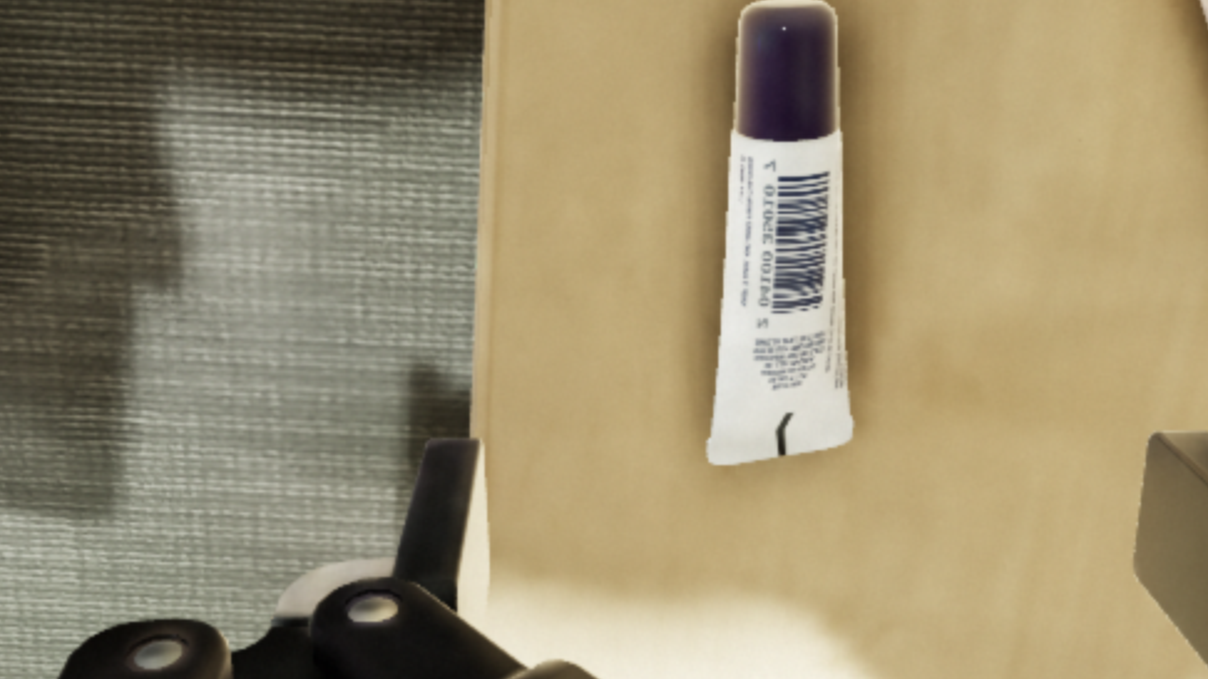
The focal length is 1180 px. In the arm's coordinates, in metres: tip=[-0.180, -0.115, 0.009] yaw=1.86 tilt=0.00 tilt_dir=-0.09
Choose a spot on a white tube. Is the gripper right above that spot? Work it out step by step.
White tube: at (794, 297)
Where the gripper would land: (755, 354)
Error right in the image ≈ 0.006 m
Error up in the image ≈ 0.012 m
Image right, in the arm's axes = (cos(yaw), sin(yaw)) = (cos(1.86), sin(1.86)) = (-0.285, 0.958)
Image up, in the arm's axes = (-sin(yaw), cos(yaw)) = (-0.958, -0.285)
Move = error right * image right + error up * image up = 0.006 * (-0.285, 0.958) + 0.012 * (-0.958, -0.285) = (-0.013, 0.002) m
Goal = tip + move = (-0.180, -0.115) + (-0.013, 0.002) = (-0.193, -0.113) m
Length of the move = sqrt((-0.013)^2 + 0.002^2) = 0.013 m
Lined up (within 0.02 m)? 0.013 < 0.02, so yes
